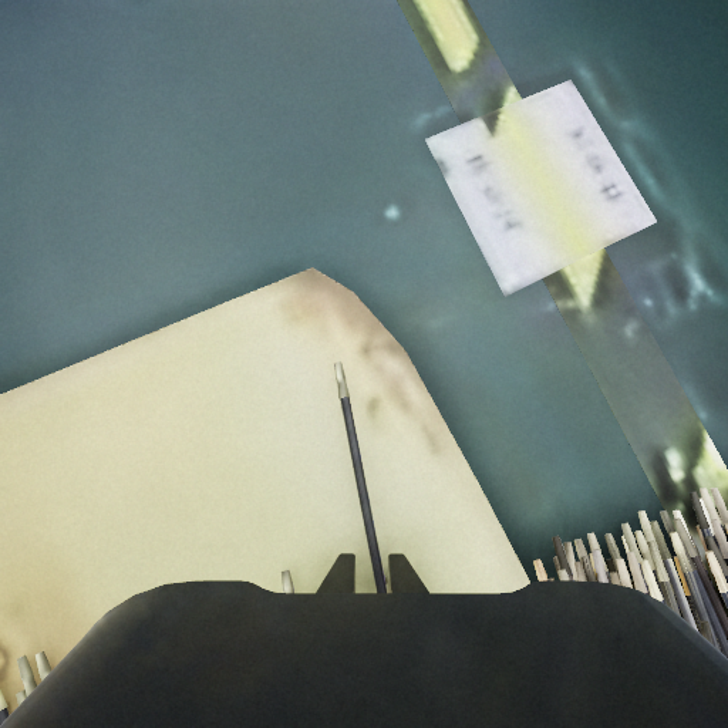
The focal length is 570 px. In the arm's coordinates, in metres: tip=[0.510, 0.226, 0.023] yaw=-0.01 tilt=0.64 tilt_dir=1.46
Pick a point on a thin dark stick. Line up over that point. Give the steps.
Thin dark stick: at (354, 459)
Where the gripper would land: (369, 566)
Error right in the picture ≈ -0.004 m
Error up in the picture ≈ 0.028 m
Picture right, in the arm's axes = (cos(yaw), sin(yaw)) = (cos(-0.01), sin(-0.01)) = (1.000, -0.010)
Picture up, in the arm's axes = (-sin(yaw), cos(yaw)) = (0.010, 1.000)
Move = error right * picture right + error up * picture up = -0.004 * (1.000, -0.010) + 0.028 * (0.010, 1.000) = (-0.004, 0.028) m
Goal = tip + move = (0.510, 0.226) + (-0.004, 0.028) = (0.506, 0.254) m
Distance to move = sqrt((-0.004)^2 + 0.028^2) = 0.028 m
Lined up before the move (within 0.02 m)? 0.028 >= 0.02, so no
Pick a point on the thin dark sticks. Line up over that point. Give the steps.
Thin dark sticks: at (566, 552)
Where the gripper would land: (369, 566)
Error right in the picture ≈ 0.054 m
Error up in the picture ≈ 0.004 m
Picture right, in the arm's axes = (cos(yaw), sin(yaw)) = (cos(-0.01), sin(-0.01)) = (1.000, -0.010)
Picture up, in the arm's axes = (-sin(yaw), cos(yaw)) = (0.010, 1.000)
Move = error right * picture right + error up * picture up = 0.054 * (1.000, -0.010) + 0.004 * (0.010, 1.000) = (0.054, 0.003) m
Goal = tip + move = (0.510, 0.226) + (0.054, 0.003) = (0.564, 0.229) m
Distance to move = sqrt(0.054^2 + 0.003^2) = 0.054 m
Lined up before the move (within 0.02 m)? 0.054 >= 0.02, so no
